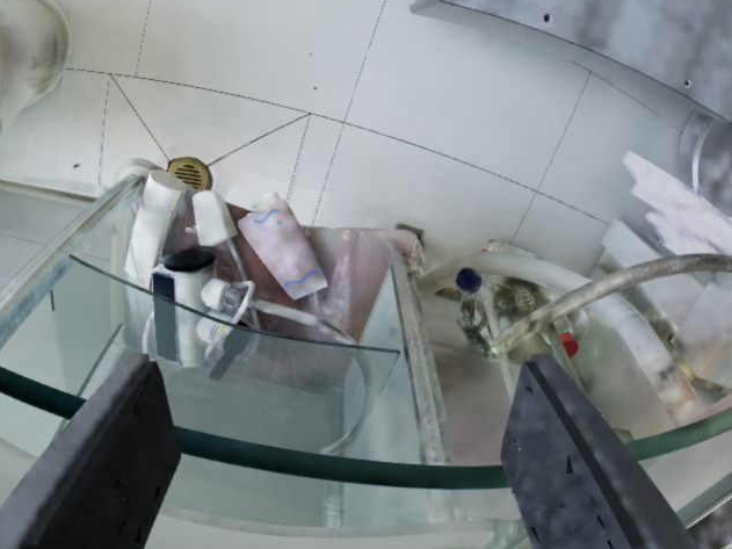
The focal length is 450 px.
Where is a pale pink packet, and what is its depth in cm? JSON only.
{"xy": [273, 225], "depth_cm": 49.8}
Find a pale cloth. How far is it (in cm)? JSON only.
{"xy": [676, 214], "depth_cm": 51.4}
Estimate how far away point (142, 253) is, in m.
0.518
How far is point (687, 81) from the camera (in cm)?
46.4
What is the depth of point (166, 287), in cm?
49.4
